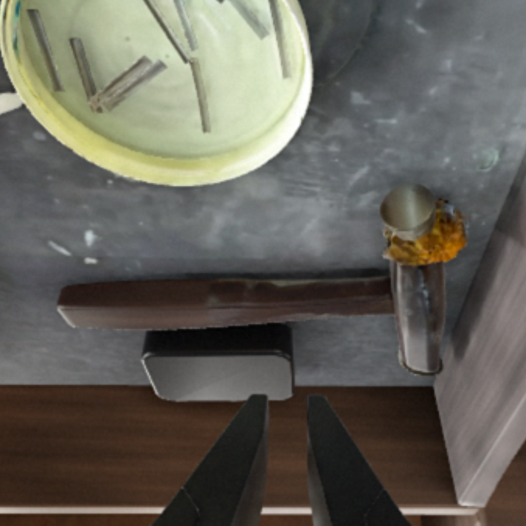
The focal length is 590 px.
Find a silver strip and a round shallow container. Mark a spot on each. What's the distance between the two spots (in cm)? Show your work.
Silver strip: pixel (205, 120), depth ≈ 24.0 cm
Round shallow container: pixel (174, 149), depth ≈ 25.3 cm
Gap in the image plane ≈ 1.8 cm
Depth gap = 25.3 - 24.0 = 1.3 cm
Total distance = sqrt(gap in the image plane^2 + depth gap^2) = sqrt(1.8^2 + 1.3^2) = 2.2 cm
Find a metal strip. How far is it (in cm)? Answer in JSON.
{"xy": [104, 92], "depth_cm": 22.9}
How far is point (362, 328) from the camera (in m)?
0.37
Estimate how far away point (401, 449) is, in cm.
40.4
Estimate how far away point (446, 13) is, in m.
0.21
